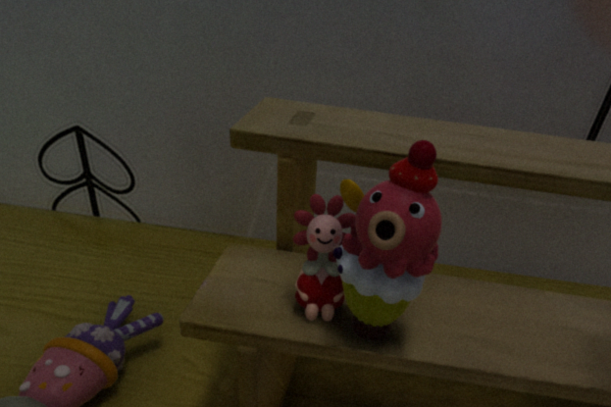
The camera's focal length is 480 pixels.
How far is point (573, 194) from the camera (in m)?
0.21
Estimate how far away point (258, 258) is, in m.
0.24
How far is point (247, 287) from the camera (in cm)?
22.0
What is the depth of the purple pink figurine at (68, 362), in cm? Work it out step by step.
Real size ≈ 4.1 cm
Endpoints: (48, 342), (98, 392)
Apparent size = √((98 - 48)² + (392 - 342)²) = 71 px
Distance = focal length · real size / apparent size = 480 · 4.1 / 71 = 27.7 cm
